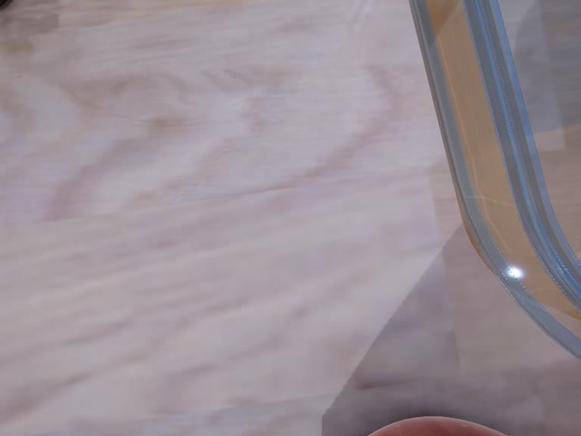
<question>Tell me if point <377, 59> is beyond 300 mm from the camera. True or false?</question>
<answer>False.</answer>
<question>what is distance of point <257, 384> to the camera
Answer in millimetres.</question>
<answer>166 mm.</answer>
<question>Depth of point <149, 311> from the viewer? Answer in millimetres.</question>
<answer>169 mm.</answer>
<question>From the camera, how far is point <299, 237>? Answer in millimetres.</question>
<answer>170 mm.</answer>
